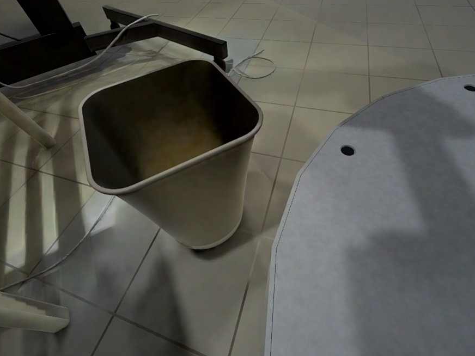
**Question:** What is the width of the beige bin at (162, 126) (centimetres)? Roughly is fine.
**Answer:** The beige bin at (162, 126) measures 24 centimeters across.

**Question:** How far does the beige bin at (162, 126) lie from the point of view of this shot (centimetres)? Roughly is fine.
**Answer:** The camera sees the beige bin at (162, 126) at a depth of 40 centimeters.

